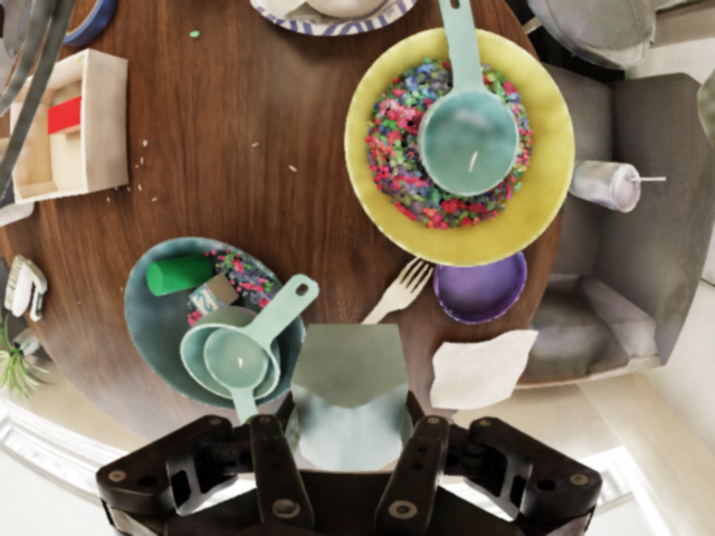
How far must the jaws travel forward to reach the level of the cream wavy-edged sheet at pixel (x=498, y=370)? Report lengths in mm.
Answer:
196
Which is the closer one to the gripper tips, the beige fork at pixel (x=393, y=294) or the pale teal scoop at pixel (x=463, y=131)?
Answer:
beige fork
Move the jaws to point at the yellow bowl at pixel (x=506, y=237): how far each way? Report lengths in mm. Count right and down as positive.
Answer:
[+123, -97]
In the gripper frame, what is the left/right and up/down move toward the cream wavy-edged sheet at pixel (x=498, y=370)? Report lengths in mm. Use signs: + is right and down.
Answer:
[+171, +46]
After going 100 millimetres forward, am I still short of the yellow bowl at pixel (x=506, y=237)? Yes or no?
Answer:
No
